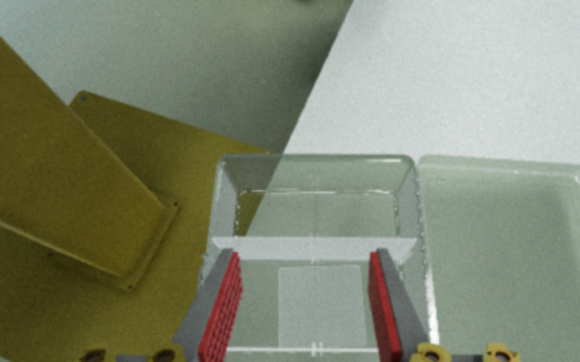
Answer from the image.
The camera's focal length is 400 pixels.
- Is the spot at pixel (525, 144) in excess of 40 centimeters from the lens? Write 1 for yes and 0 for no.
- 0
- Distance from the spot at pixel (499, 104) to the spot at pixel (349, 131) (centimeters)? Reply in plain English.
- The straight-line distance between the spot at pixel (349, 131) and the spot at pixel (499, 104) is 11.9 centimeters.
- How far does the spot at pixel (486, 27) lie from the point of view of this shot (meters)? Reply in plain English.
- Looking through the camera, the spot at pixel (486, 27) is about 0.336 meters away.
